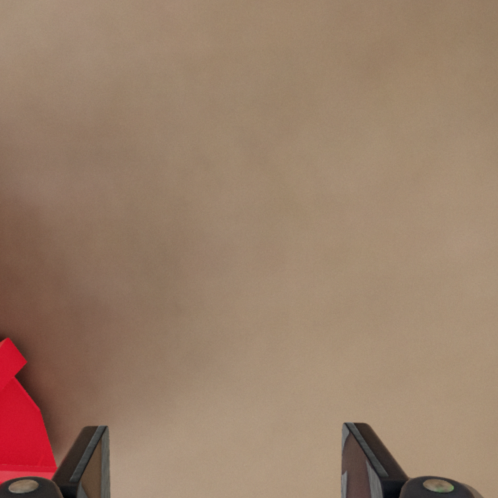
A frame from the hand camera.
Is point x=263, y=143 beyond where the jaws end up after a 4.6 centimetres advance along their pointing direction?
yes
Is the gap between the fingertips and point x=14, y=60 smaller than 30 centimetres?
yes
Move the jaws to point at point x=263, y=143: how far each way in cm? Roughly is fine. Spell it out.
two centimetres right, nine centimetres up
